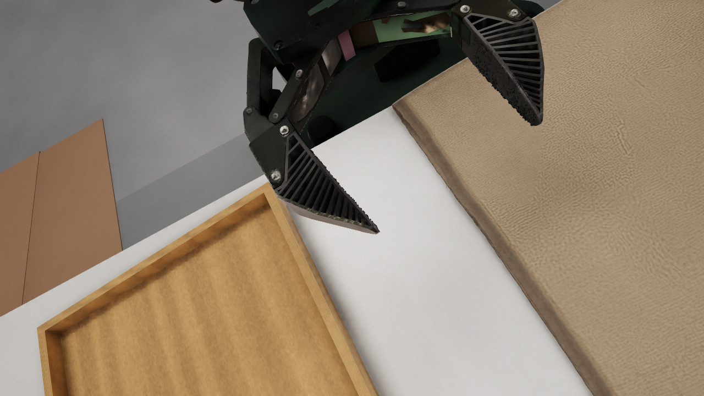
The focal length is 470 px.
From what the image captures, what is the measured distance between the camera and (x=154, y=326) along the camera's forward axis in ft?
1.406

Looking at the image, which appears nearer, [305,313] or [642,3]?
[305,313]

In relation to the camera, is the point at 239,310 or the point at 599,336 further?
the point at 239,310

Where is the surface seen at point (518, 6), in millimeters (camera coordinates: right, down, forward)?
(364, -418, 1033)

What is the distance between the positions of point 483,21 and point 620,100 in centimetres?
20.9

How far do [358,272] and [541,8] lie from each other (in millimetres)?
869

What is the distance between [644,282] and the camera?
32.8 cm

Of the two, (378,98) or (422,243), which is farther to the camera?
(378,98)

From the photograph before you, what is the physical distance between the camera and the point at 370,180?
0.433 meters

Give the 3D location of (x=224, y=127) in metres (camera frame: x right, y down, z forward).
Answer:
(-0.427, -0.235, 1.588)

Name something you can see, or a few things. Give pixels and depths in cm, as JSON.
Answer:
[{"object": "wooden tray", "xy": [341, 346], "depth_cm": 35.3}]

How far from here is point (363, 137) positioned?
45.5 cm

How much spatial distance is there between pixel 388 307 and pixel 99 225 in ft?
4.815

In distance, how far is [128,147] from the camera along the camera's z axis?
1.684 m

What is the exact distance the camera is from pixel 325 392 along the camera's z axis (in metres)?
0.359

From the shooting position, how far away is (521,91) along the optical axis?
0.231 m

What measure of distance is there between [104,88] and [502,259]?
1.904 metres

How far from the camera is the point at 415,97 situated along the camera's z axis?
1.467ft
